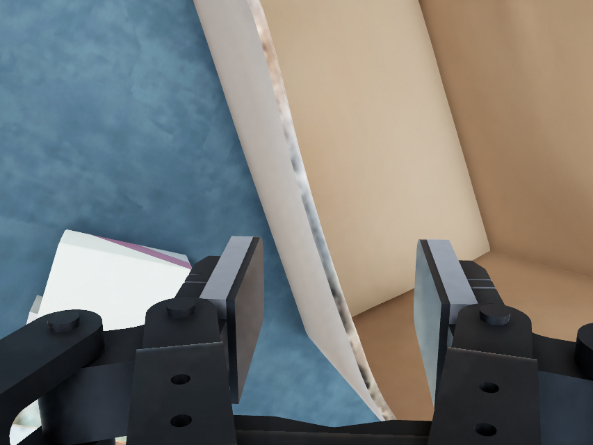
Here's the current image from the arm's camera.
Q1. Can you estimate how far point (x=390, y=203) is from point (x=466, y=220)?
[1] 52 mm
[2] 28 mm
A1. 1

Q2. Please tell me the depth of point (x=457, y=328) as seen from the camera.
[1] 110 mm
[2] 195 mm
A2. 1

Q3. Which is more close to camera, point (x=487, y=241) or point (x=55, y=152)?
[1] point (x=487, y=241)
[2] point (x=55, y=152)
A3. 2

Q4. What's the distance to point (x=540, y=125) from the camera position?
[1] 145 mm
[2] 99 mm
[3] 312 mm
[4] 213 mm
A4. 3

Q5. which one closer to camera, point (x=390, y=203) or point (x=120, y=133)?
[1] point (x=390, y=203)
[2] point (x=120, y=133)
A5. 2

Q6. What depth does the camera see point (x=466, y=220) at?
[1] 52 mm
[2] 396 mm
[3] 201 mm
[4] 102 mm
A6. 2

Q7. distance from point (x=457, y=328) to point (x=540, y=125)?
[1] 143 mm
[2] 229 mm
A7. 2

